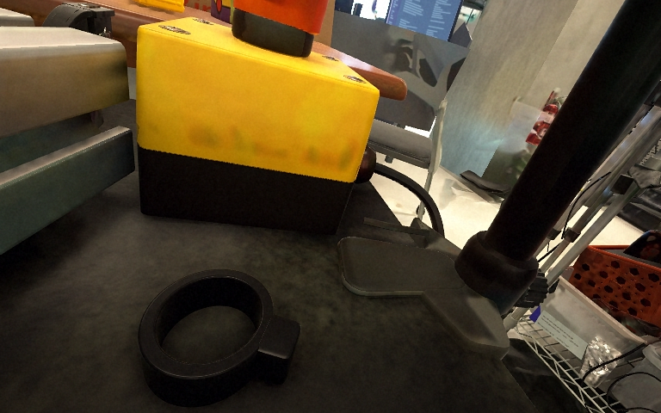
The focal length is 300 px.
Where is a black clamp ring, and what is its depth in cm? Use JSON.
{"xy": [222, 285], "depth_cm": 7.7}
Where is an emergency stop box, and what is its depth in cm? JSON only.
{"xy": [247, 143], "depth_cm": 9.5}
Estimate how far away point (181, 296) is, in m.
0.071
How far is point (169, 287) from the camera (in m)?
0.069
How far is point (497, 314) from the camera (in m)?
0.102
